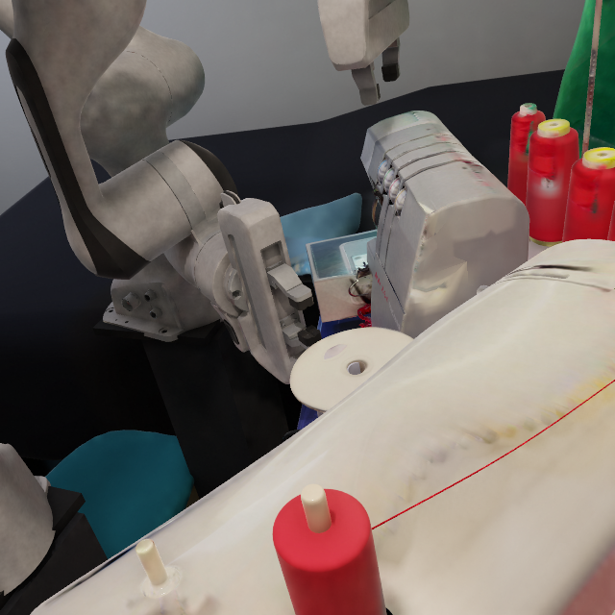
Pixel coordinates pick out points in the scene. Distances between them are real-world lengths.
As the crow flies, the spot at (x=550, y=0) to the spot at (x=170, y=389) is 1848 mm.
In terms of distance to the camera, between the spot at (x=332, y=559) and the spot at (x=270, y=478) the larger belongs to the spot at (x=270, y=478).
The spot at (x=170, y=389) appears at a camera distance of 1037 mm.
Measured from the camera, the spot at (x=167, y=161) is 666 mm away.
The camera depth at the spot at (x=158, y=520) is 1067 mm.
